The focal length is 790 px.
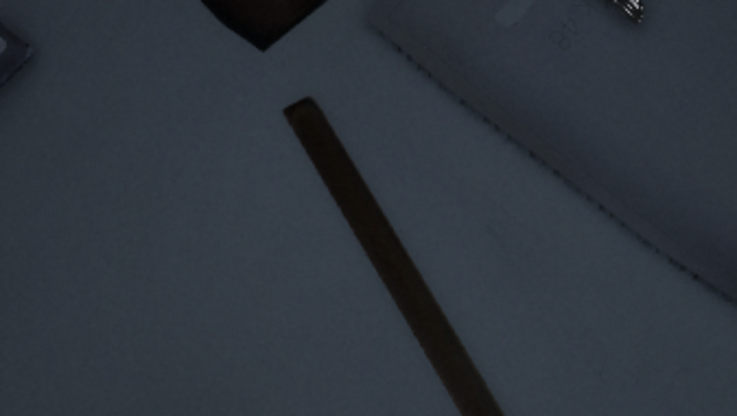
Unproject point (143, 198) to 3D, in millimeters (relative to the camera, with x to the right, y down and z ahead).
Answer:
(-145, -6, 528)

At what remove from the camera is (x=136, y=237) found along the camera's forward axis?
0.52 metres

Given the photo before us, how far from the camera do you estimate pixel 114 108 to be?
0.54 metres

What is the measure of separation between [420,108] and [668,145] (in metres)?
0.18

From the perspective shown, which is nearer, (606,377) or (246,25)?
(606,377)

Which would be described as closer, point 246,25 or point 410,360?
point 410,360

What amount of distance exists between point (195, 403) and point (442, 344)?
0.525 ft

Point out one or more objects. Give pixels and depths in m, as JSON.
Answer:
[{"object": "long wooden ruler", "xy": [300, 119], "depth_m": 0.537}]

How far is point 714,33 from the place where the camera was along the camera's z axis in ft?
1.83

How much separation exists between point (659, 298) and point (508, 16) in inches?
8.84

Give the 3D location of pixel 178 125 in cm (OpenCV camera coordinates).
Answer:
(-12.5, -5.4, 53.7)

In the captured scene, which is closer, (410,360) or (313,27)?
(410,360)

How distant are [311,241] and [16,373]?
19.7cm

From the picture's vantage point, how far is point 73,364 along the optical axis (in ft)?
1.67

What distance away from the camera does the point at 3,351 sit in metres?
0.51

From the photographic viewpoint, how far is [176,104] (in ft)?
1.77

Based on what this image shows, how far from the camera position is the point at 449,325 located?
515 millimetres

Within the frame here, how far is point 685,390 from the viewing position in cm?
51.1
